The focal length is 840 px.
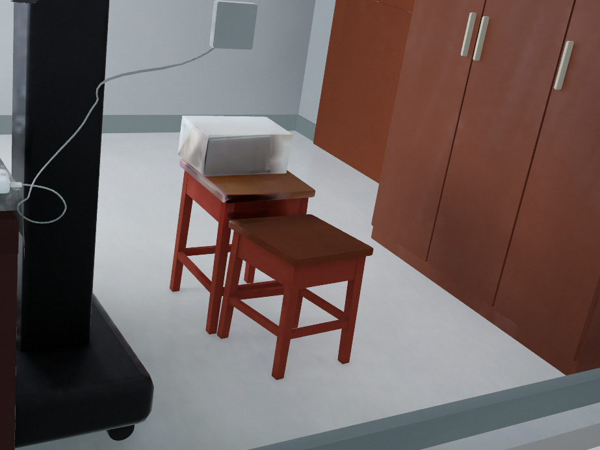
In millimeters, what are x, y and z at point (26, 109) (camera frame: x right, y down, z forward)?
(-613, -259, 1886)

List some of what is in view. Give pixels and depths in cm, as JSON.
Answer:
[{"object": "wooden seat", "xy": [256, 192], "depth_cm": 268.1}, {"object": "white box", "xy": [236, 148], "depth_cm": 276.9}, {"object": "white power bank", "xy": [0, 186], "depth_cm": 151.5}]

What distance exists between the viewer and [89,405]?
2016mm

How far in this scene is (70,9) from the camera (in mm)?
1842

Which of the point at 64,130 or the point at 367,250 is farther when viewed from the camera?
the point at 367,250

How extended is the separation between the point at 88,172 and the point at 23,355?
50.4cm

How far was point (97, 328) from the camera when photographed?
2281mm

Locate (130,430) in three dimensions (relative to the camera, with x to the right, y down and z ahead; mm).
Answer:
(-445, 540, 2180)

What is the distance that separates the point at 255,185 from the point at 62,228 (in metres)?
0.840

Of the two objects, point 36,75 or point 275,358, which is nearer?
point 36,75

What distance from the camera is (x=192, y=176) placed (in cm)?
283.7

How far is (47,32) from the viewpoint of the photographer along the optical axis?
183.7 centimetres

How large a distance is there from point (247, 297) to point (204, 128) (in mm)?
577

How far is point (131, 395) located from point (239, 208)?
0.799 metres

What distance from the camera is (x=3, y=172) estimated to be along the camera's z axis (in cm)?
155.3

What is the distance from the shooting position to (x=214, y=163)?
2.755m

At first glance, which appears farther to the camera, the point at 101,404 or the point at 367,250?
the point at 367,250

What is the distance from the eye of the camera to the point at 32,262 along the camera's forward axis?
79.90 inches
